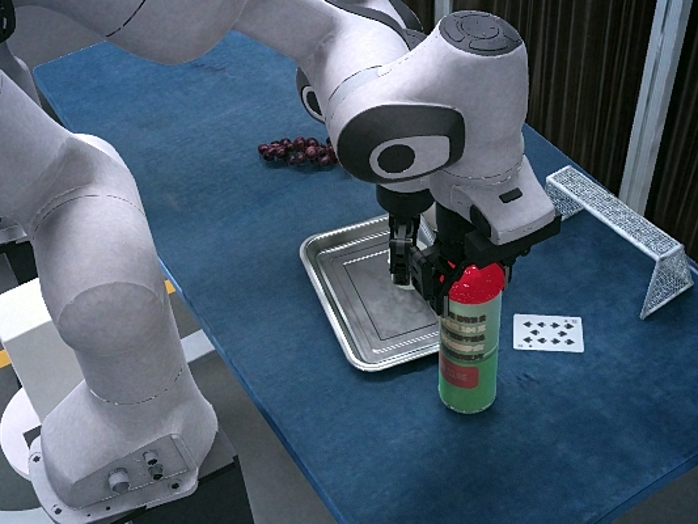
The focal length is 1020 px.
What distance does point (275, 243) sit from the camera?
143.4cm

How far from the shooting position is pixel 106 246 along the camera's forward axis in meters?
0.890

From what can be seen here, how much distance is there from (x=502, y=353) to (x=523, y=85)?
0.489 meters

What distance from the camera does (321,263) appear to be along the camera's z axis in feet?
4.589

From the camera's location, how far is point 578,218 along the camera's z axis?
1.435m

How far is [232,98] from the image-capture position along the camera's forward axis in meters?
1.669

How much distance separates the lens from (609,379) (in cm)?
124.2

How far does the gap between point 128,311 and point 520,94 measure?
384 millimetres

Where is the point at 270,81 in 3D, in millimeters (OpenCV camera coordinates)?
(-131, -300, 1695)

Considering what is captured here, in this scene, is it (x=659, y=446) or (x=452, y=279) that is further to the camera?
(x=659, y=446)

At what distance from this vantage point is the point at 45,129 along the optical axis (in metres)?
0.852

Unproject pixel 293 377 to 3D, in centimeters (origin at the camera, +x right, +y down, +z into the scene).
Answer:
(-6.9, 14.4, 126.9)

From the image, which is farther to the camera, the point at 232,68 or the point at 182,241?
the point at 232,68

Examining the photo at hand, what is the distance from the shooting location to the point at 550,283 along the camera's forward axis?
1.353 meters

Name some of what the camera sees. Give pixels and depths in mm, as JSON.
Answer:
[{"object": "white mesh rack", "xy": [677, 267], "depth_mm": 1330}, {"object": "white playing card", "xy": [551, 333], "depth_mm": 1292}]

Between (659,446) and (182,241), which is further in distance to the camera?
(182,241)

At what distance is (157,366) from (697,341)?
668mm

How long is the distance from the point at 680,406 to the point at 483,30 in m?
0.579
